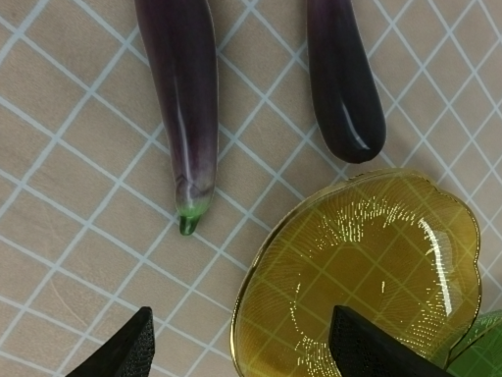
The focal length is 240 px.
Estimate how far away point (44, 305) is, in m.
0.179
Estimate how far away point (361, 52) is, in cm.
16.0
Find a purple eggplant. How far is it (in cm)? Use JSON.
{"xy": [174, 2], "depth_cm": 12.3}
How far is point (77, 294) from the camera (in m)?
0.183
